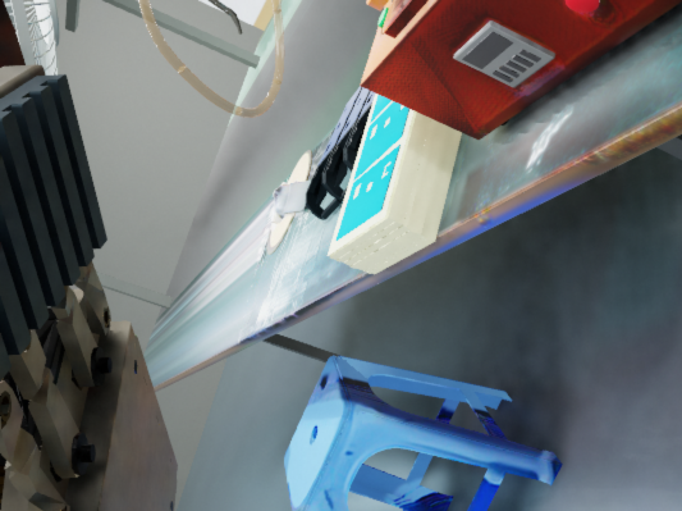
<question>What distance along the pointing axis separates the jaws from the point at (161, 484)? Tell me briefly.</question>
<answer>11.4 centimeters.</answer>
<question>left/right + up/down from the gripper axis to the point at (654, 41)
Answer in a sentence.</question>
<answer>The gripper should go 14.6 centimeters right and 8.5 centimeters down.</answer>
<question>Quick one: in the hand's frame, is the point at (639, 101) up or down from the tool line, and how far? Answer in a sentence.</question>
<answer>In gripper coordinates, the vertical correction needed to align with the point at (639, 101) is 11.5 centimeters down.</answer>
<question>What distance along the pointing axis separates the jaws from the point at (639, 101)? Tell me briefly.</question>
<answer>39.1 centimeters.</answer>
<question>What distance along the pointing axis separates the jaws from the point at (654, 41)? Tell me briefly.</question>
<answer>41.6 centimeters.</answer>
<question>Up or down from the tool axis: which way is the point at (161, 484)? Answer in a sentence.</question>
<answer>In the gripper's own frame, the vertical direction toward the point at (161, 484) is down.</answer>
